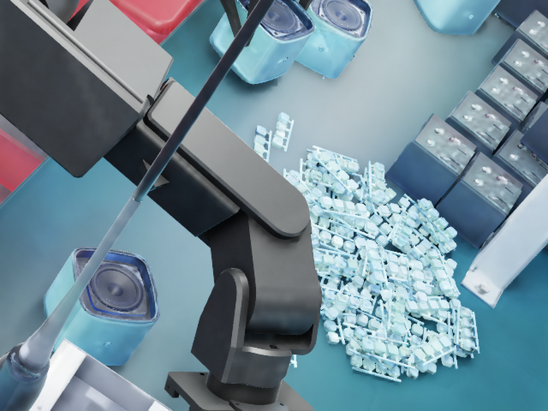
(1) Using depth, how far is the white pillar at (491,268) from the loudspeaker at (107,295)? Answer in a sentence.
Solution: I get 0.48 meters.
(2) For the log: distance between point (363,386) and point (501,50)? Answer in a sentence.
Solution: It comes to 0.58 meters.
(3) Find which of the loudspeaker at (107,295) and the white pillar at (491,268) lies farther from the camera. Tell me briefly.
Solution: Probably the white pillar.
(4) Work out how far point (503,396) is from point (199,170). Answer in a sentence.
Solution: It comes to 0.51 meters.
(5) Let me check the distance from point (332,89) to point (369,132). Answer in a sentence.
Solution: I'd say 0.06 meters.
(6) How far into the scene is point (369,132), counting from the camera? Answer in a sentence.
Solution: I'd say 1.79 meters.
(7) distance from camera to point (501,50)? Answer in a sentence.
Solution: It's roughly 1.97 meters from the lens.
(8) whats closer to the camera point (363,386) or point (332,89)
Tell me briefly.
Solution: Looks like point (363,386).
